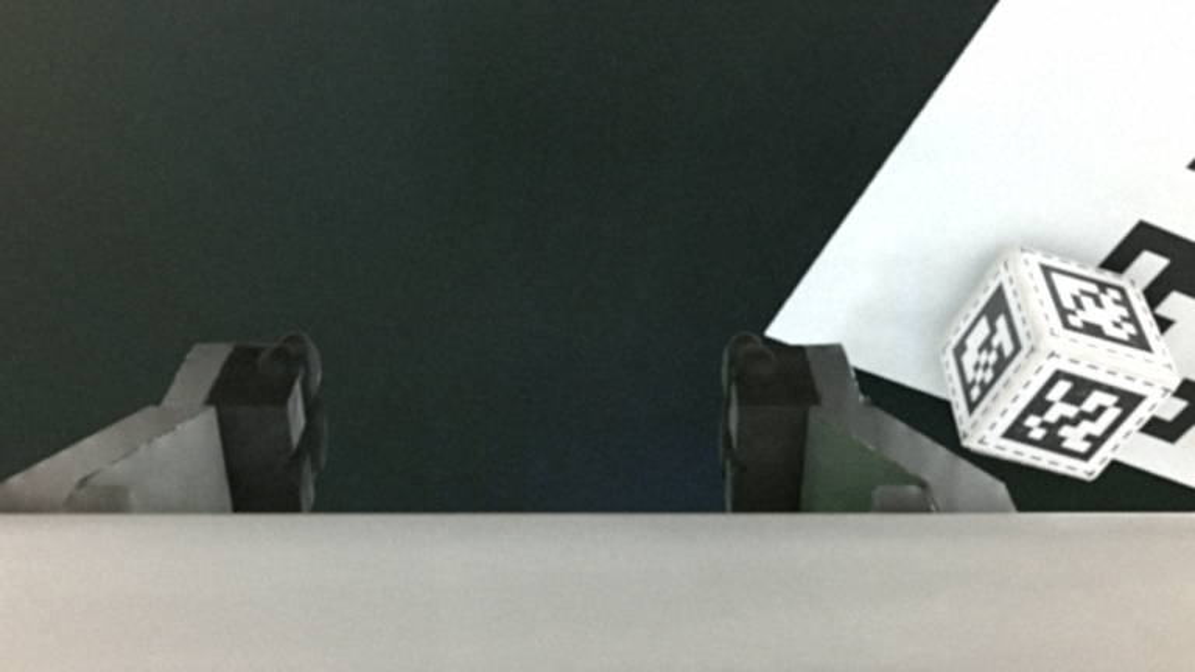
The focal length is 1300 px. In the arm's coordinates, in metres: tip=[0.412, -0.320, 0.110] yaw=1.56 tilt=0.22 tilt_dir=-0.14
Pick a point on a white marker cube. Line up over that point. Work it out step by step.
White marker cube: at (1016, 380)
Going straight down, the gripper lands at: (557, 54)
Gap right in the picture ≈ 0.085 m
Gap up in the picture ≈ -0.049 m
Picture right, in the arm's axes = (cos(yaw), sin(yaw)) = (cos(1.56), sin(1.56)) = (0.011, 1.000)
Picture up, in the arm's axes = (-sin(yaw), cos(yaw)) = (-1.000, 0.011)
Move = gap right * picture right + gap up * picture up = 0.085 * (0.011, 1.000) + (-0.049) * (-1.000, 0.011) = (0.050, 0.084) m
Target = tip + move = (0.412, -0.320) + (0.050, 0.084) = (0.462, -0.236) m
Length of the move = sqrt(0.050^2 + 0.084^2) = 0.098 m
Lined up to begin with (within 0.02 m)? 0.098 >= 0.02, so no
